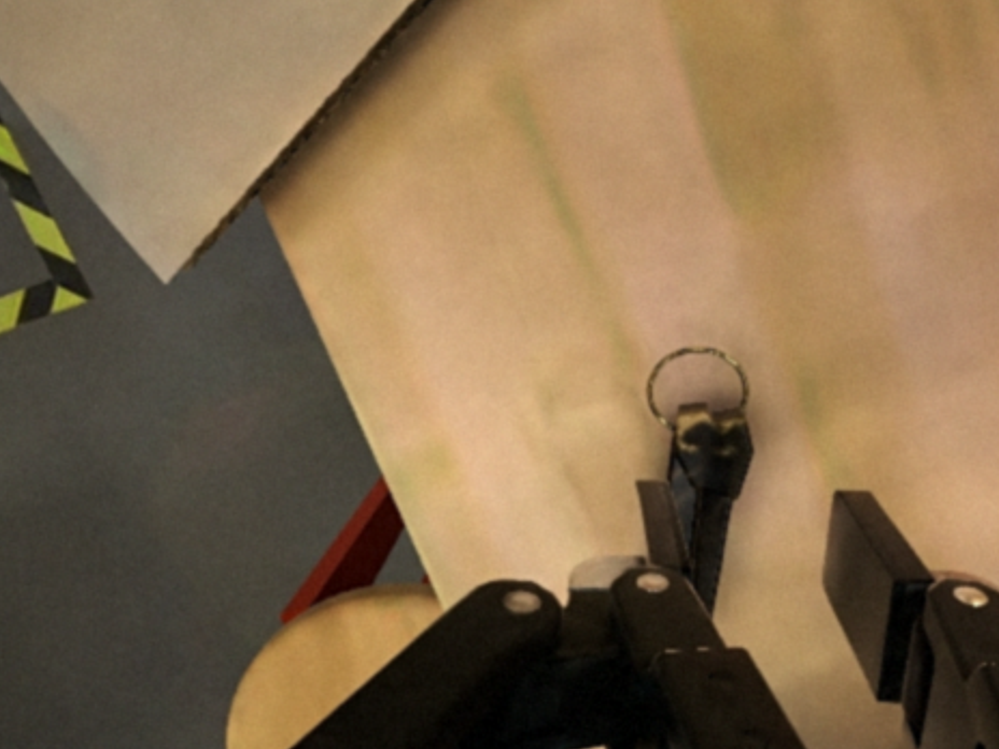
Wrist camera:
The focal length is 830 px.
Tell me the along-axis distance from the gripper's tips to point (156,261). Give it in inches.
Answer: Around 1.0in forward.
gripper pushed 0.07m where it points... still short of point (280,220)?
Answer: No
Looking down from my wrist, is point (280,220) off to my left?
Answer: Yes
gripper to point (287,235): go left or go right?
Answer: For point (287,235), it's left.
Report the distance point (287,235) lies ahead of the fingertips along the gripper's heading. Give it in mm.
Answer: That'd be 38mm.
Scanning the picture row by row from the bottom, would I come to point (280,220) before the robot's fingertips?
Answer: No.
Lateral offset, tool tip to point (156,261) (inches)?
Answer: Just about 4.8in to the left.
